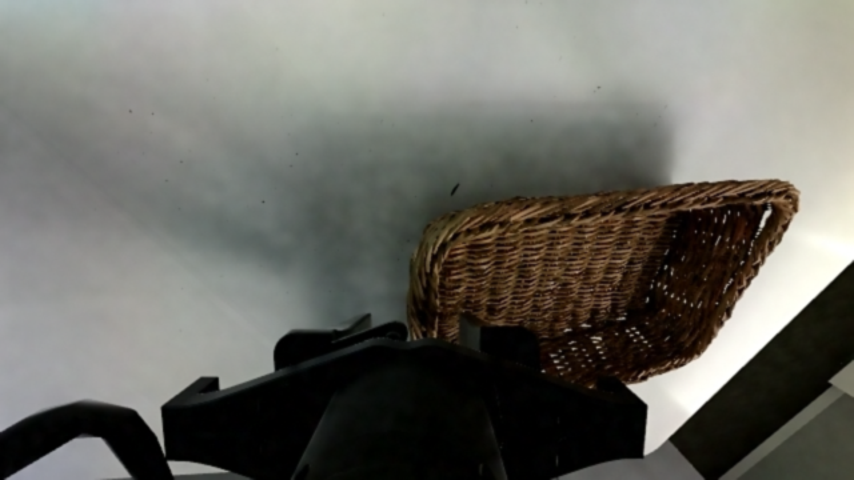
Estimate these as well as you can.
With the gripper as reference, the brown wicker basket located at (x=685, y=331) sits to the right.
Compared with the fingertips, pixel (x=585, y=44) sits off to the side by 11 centimetres to the right.
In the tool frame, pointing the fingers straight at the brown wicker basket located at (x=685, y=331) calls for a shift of 26 centimetres to the right and 4 centimetres down.
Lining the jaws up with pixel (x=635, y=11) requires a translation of 14 centimetres to the right and 21 centimetres up.
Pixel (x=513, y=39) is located 19 centimetres from the end effector's fingertips.
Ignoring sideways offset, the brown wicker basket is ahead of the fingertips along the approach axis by 10 centimetres.
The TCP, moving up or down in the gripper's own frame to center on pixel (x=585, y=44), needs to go 18 centimetres up.
